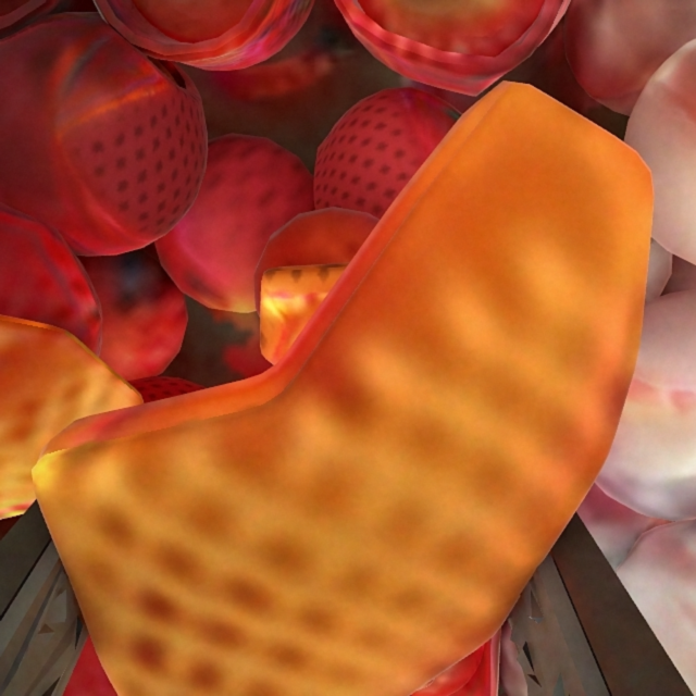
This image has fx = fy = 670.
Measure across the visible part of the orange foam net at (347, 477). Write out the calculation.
Real size ≈ 7.2 cm
Opposite edges: (104, 670), (650, 237)
Apparent size = sqrt((650 - 104)^2 + (670 - 237)^2) = 697 px
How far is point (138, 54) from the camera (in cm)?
20.2
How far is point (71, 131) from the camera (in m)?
0.190
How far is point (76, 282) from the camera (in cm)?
20.5
